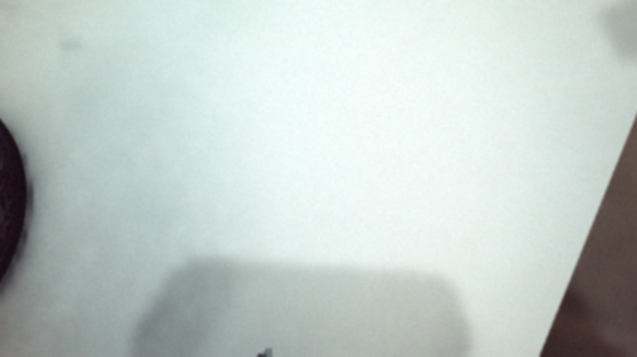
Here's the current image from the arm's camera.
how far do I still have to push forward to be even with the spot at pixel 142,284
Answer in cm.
Roughly 4.9 cm ahead of the tips.
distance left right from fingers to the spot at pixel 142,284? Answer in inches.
About 2.2 in left, I think.
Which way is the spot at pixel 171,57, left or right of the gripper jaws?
Confirmed: left.
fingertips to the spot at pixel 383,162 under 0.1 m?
Yes
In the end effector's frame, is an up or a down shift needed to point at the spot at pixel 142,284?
Shift down.
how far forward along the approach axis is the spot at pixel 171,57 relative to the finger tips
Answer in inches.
3.7 in in the pointing direction.
